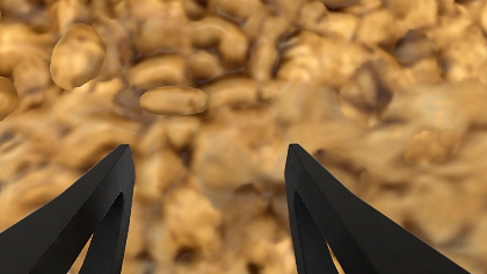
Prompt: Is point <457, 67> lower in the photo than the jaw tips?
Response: no

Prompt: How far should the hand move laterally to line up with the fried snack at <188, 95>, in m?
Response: left 0.012 m

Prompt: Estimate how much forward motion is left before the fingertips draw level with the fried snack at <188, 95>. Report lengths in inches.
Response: 2.5 in

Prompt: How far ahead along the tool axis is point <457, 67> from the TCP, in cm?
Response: 8.2 cm

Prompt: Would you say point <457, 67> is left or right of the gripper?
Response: right

